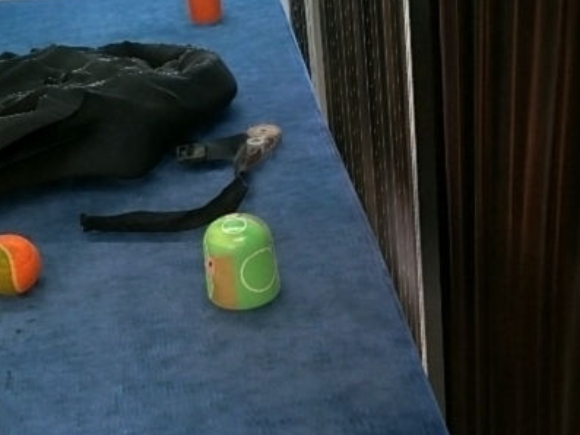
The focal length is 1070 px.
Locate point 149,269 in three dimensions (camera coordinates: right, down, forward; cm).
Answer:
(-11.3, 4.2, 87.4)

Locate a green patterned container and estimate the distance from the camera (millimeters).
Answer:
(253, 278), 796 millimeters

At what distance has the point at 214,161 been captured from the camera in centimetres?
104.4

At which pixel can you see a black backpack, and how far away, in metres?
(126, 127), 0.985 metres

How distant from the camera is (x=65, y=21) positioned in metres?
1.472

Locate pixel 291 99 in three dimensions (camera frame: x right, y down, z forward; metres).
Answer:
(0.002, -0.127, 1.164)

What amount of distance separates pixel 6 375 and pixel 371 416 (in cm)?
26.3

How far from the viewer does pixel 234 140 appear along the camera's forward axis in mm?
1041

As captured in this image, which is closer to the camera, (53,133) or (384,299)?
(384,299)

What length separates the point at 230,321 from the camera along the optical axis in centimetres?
79.5

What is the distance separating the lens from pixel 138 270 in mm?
873

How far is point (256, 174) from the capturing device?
1.010 m

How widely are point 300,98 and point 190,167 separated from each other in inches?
7.30

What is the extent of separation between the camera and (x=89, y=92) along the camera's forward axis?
3.144ft

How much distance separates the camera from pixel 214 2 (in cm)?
140.7

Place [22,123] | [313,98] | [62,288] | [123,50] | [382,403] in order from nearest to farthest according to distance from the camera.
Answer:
[382,403], [62,288], [22,123], [313,98], [123,50]

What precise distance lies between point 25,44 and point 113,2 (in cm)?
18.0

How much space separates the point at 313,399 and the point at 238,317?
118mm

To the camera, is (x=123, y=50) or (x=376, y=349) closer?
(x=376, y=349)
